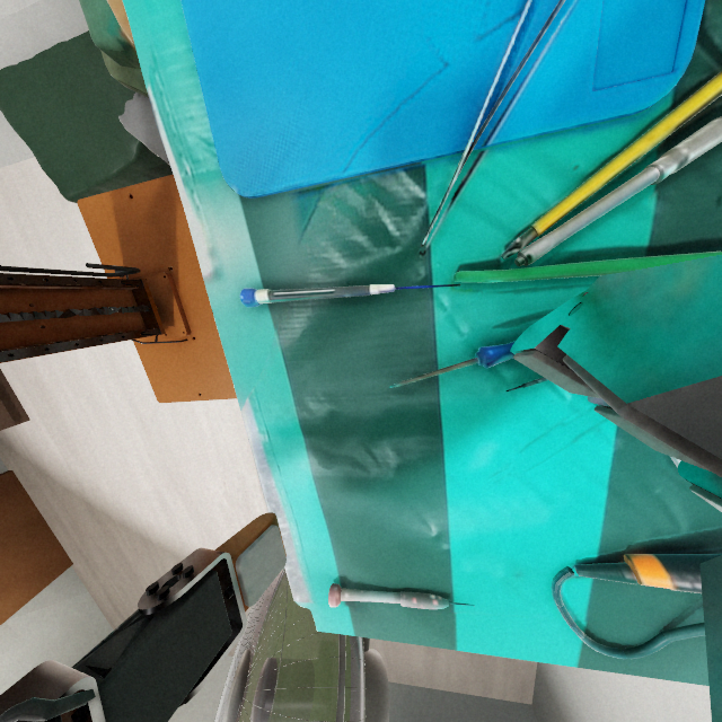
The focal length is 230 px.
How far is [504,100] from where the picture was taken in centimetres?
9.1

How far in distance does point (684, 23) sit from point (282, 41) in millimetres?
147

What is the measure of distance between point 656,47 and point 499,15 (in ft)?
0.188

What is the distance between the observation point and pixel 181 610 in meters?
0.083

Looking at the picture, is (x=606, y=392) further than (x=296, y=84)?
No

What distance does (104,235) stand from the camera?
0.600 meters

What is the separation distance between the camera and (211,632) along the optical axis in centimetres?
9.0

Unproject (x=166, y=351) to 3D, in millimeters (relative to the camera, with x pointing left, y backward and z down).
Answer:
(582, -677, -29)

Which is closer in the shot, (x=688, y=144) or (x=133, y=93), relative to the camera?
(x=688, y=144)

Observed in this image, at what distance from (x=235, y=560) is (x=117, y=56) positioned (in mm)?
1001

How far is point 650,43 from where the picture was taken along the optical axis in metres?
0.082

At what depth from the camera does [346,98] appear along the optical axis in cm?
9.8

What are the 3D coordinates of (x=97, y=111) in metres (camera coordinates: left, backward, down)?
(0.708, -0.608, -0.671)

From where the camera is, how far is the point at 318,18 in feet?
0.301

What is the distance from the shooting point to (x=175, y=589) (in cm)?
8.7

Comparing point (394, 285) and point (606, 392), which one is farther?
point (394, 285)
